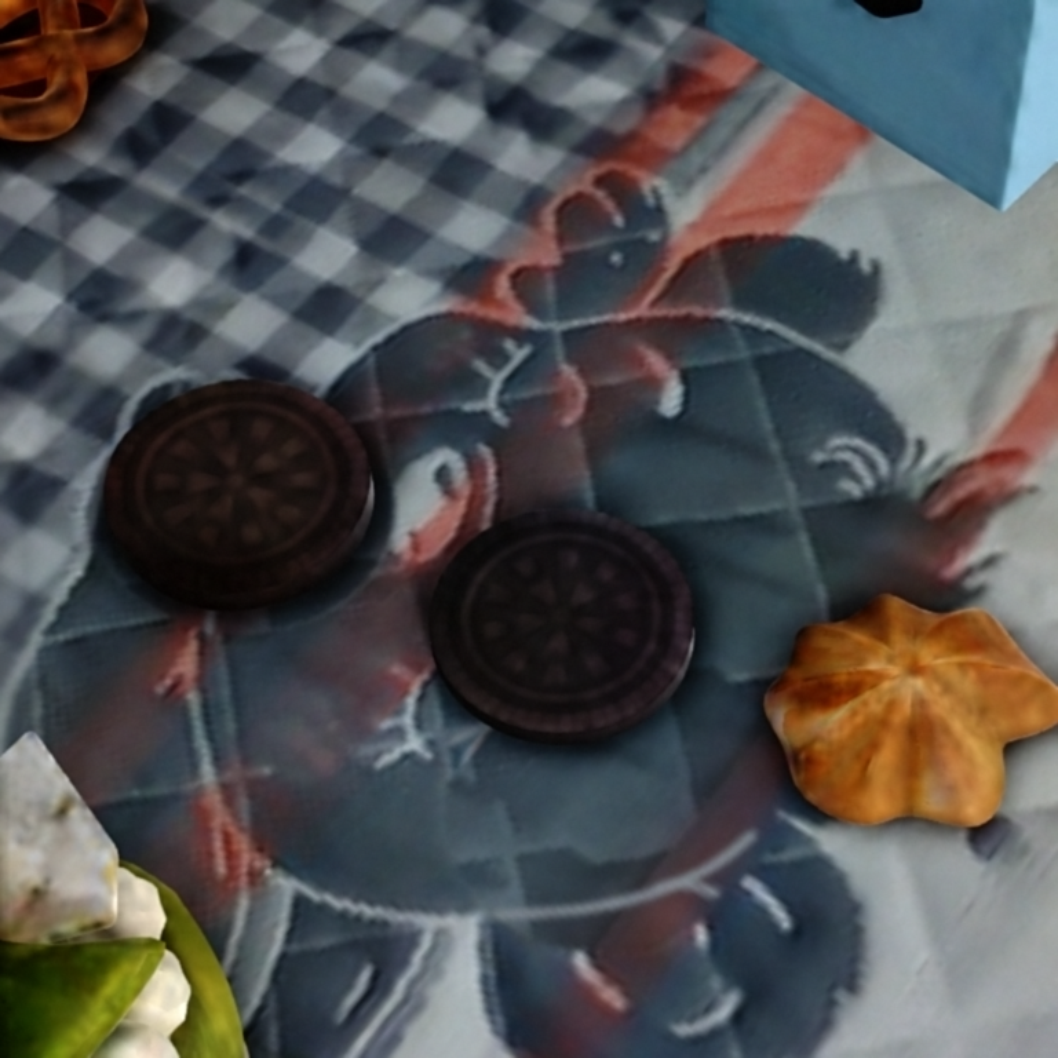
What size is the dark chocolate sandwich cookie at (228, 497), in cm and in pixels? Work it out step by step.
Real span ≈ 4.7 cm
Edges: (113, 536), (366, 452)
Apparent span = √((366 - 113)² + (536 - 452)²) = 267 px
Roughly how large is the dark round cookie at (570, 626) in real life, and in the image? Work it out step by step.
Real span ≈ 4.5 cm
Edges: (428, 626), (693, 626)
Apparent span = 693 - 428 = 265 px
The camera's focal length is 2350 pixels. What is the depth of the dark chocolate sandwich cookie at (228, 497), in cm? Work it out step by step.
Depth = focal length · real span / apparent span = 2350 · 4.7 / 267 = 41.4 cm
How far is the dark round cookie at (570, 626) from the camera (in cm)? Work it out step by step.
Depth = focal length · real span / apparent span = 2350 · 4.5 / 265 = 39.9 cm
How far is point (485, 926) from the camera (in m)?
0.373
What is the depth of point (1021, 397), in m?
0.426
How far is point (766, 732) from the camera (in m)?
0.390
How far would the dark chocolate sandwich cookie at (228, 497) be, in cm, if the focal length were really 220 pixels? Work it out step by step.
Depth = focal length · real span / apparent span = 220 · 4.7 / 267 = 3.9 cm
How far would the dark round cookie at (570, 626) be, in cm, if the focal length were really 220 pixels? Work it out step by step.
Depth = focal length · real span / apparent span = 220 · 4.5 / 265 = 3.7 cm
